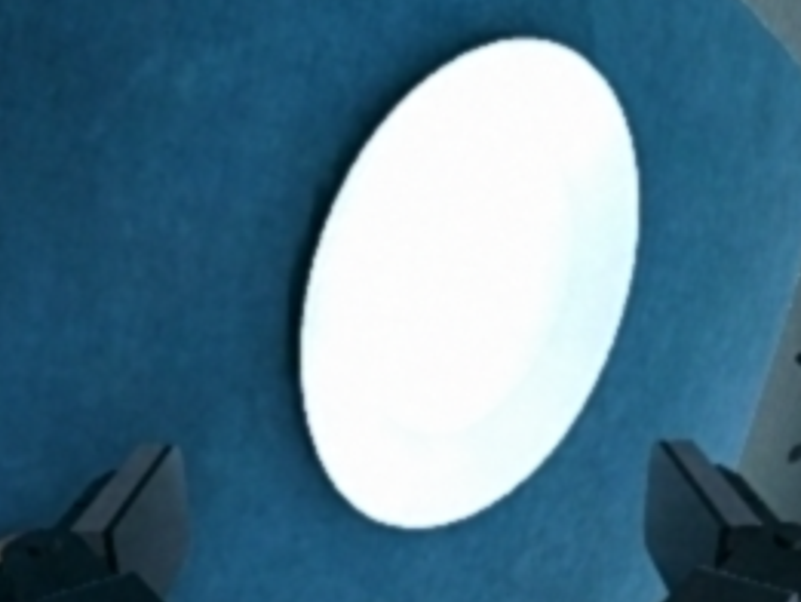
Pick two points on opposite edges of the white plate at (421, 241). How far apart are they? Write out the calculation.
True size: about 19.8 cm
Opposite edges: (388, 524), (549, 43)
Apparent size = sqrt((549 - 388)^2 + (524 - 43)^2) = 507 px
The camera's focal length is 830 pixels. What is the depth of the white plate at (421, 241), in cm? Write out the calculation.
Distance from the camera = focal length * true size / apparent size = 830 * 19.8 / 507 = 32.4 cm
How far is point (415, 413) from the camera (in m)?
0.337
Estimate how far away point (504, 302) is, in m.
0.359
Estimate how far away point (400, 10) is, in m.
0.265
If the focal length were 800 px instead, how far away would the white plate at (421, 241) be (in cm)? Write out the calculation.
Distance from the camera = focal length * true size / apparent size = 800 * 19.8 / 507 = 31.2 cm
